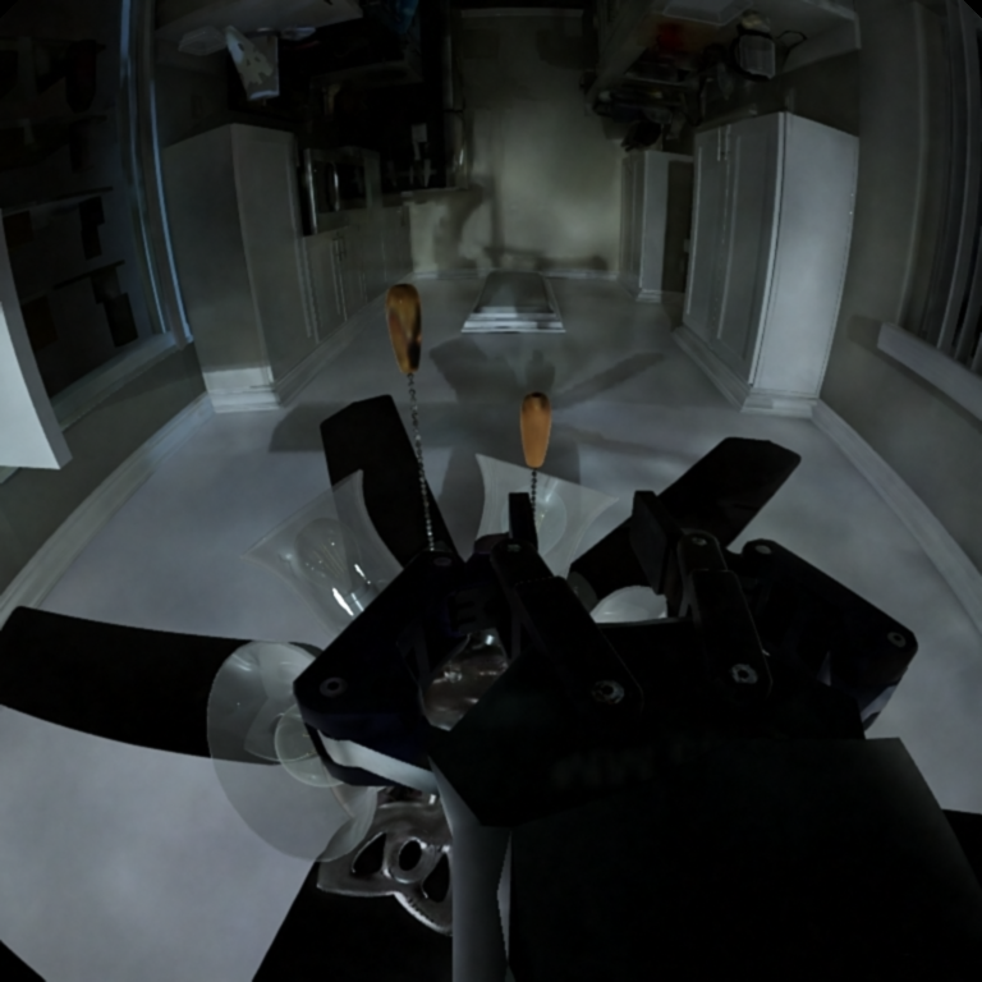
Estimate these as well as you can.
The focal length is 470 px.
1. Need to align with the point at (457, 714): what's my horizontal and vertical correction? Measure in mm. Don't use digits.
Left by fifty-nine millimetres; down by two hundred seventeen millimetres
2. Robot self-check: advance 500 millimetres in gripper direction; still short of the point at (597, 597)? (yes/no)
No
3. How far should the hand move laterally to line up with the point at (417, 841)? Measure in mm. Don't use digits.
Left by ninety millimetres
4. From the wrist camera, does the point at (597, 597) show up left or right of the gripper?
Right
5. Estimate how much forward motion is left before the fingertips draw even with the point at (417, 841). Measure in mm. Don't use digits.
Seven millimetres
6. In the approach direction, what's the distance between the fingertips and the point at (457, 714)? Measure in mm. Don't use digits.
Eighty-eight millimetres
